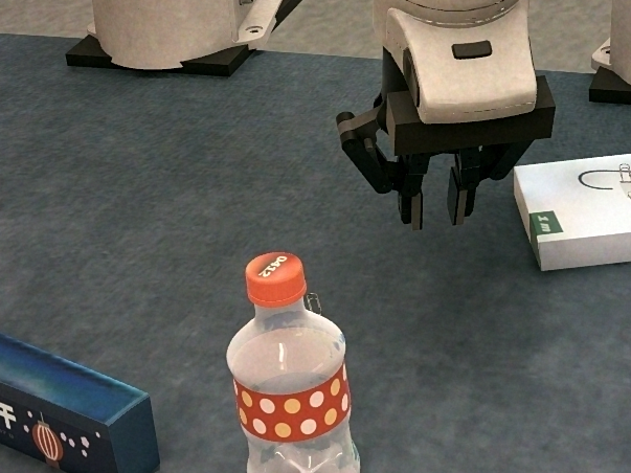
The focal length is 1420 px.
As far as I can tell, the dark blue box seen at (19, 381) is 83.8 cm from the camera.
As far as I can tell, the spot at pixel (534, 420) is 84.2 cm from the camera.
As far as I can tell, the spot at pixel (207, 27) is 131.4 cm from the camera.
As far as I can tell, the clear bottle seen at (269, 383) is 73.0 cm from the camera.
As far as I can tell, the spot at pixel (341, 250) is 102.9 cm from the camera.
As far as I can tell, the spot at pixel (347, 260) is 101.7 cm from the camera.
From the viewpoint of this photo, the spot at pixel (96, 42) is 137.5 cm away.
